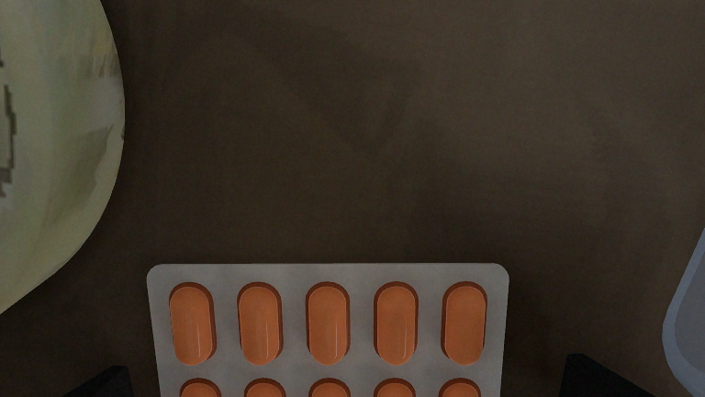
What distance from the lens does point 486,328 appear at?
0.11m

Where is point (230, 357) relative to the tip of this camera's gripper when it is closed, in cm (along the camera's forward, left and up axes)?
(0.1, 2.4, 0.5)

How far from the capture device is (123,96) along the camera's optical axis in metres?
0.10

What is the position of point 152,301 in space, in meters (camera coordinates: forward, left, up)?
(0.108, 0.040, -0.021)

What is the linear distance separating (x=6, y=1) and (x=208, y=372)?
7.7 centimetres

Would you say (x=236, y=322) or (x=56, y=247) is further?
(x=236, y=322)

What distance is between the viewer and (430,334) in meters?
0.11

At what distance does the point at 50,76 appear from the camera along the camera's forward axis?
2.89 inches

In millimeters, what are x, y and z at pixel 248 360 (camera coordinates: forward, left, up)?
(107, 21, -32)

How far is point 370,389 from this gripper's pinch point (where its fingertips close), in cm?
0.6

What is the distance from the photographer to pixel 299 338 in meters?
0.11

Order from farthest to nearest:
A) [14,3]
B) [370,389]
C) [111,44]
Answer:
1. [370,389]
2. [111,44]
3. [14,3]

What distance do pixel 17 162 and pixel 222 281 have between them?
4.3 cm

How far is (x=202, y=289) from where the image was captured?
0.11 m

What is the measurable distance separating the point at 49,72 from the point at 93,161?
19 millimetres

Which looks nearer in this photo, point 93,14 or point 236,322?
point 93,14

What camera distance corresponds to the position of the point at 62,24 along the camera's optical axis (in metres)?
0.08

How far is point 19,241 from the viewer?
0.259ft

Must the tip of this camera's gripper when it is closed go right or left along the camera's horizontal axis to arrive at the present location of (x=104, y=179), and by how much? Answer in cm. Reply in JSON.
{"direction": "left", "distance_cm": 4.3}

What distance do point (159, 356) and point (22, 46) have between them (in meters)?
0.07

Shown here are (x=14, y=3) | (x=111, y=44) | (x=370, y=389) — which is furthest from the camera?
(x=370, y=389)

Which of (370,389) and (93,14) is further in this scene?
(370,389)

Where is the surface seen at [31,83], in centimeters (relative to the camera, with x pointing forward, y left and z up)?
(7.3, 4.3, 1.6)

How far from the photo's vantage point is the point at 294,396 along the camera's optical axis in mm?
114

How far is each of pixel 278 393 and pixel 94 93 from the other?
0.224 ft
